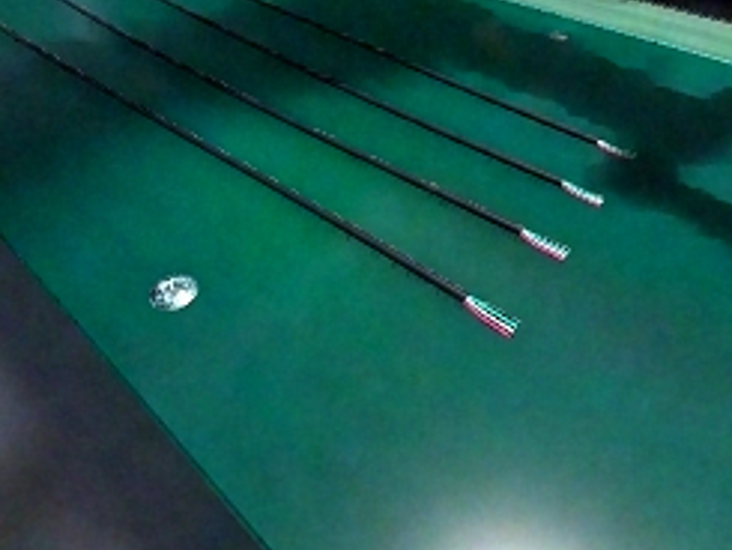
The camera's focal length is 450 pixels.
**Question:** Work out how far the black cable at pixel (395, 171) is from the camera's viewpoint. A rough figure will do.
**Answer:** 7 inches.

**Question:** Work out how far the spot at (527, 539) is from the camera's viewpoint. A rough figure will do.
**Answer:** 4 inches.

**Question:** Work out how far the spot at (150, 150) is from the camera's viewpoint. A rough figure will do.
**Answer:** 7 inches.

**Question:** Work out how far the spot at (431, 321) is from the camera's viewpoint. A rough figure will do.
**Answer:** 5 inches.

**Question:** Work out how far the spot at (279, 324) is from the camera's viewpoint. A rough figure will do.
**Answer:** 5 inches.

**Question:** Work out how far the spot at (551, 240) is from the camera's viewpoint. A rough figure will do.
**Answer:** 6 inches.

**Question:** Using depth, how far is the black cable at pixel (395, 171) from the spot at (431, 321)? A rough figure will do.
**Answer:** 3 inches.

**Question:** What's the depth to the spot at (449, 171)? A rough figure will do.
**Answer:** 7 inches.

